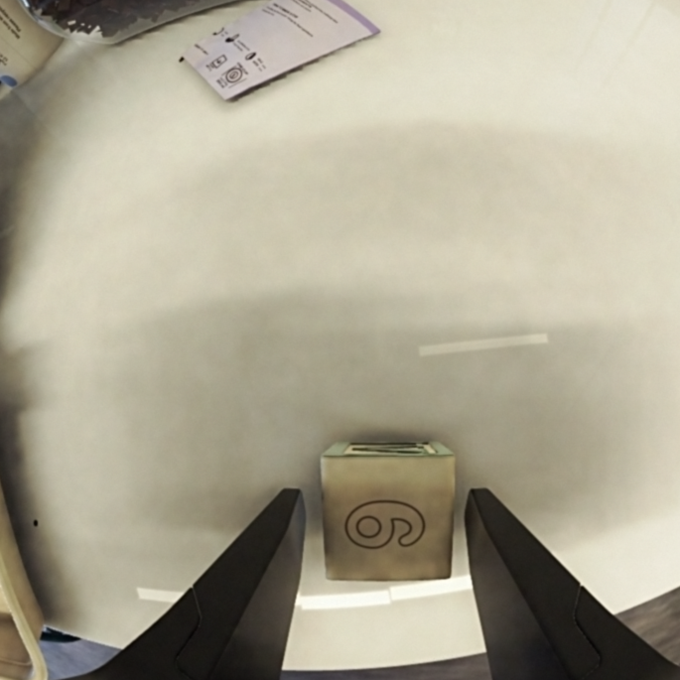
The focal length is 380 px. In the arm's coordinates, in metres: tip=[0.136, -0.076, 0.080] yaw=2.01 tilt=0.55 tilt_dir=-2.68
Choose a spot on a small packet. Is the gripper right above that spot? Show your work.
Small packet: pixel (250, 57)
Spot straight below the gripper: (385, 482)
Gap right in the picture ≈ -0.056 m
Gap up in the picture ≈ 0.169 m
Picture right, in the arm's axes = (cos(yaw), sin(yaw)) = (cos(2.01), sin(2.01)) = (-0.425, 0.905)
Picture up, in the arm's axes = (-sin(yaw), cos(yaw)) = (-0.905, -0.425)
Move = gap right × picture right + gap up × picture up = -0.056 × (-0.425, 0.905) + 0.169 × (-0.905, -0.425) = (-0.129, -0.123) m
Target = tip + move = (0.136, -0.076) + (-0.129, -0.123) = (0.007, -0.199) m
Length of the move = √((-0.129)² + (-0.123)²) = 0.178 m
Lined up (within 0.02 m)? 0.178 ≥ 0.02, so no
